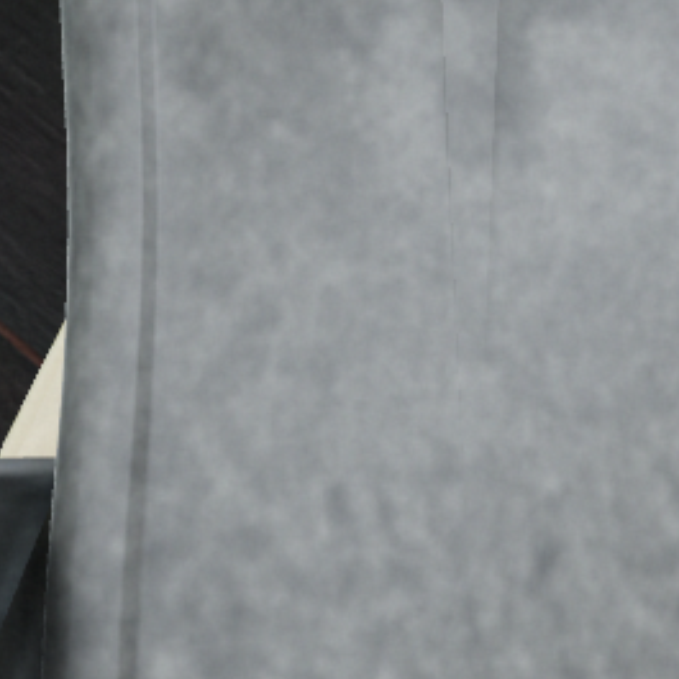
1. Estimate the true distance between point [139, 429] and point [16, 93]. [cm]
Around 92.9 centimetres.
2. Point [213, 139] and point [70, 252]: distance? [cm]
I get 1.0 centimetres.
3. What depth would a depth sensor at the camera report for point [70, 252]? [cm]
Roughly 7.9 centimetres.
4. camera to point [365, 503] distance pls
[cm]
Maybe 7.4 centimetres.
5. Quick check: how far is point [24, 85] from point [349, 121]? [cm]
About 92.5 centimetres apart.
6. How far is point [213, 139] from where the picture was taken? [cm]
7.9 centimetres, roughly.
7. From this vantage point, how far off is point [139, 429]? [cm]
Estimated at 7.6 centimetres.
